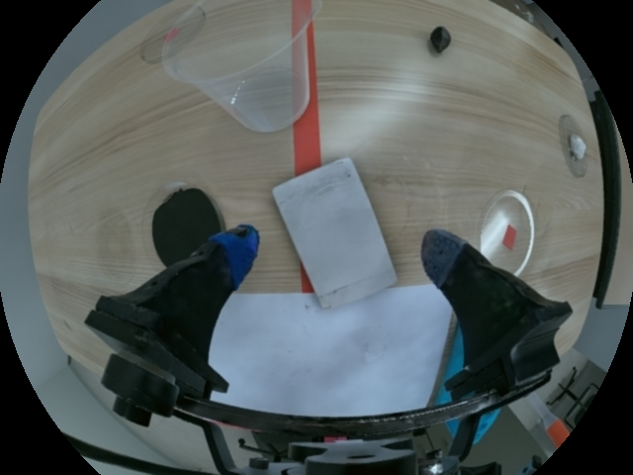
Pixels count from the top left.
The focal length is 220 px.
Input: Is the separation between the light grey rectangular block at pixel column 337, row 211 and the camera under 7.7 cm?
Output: no
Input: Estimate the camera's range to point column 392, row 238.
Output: 16.7 cm
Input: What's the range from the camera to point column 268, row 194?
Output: 16.5 cm
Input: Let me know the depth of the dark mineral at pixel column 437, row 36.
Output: 12.2 cm
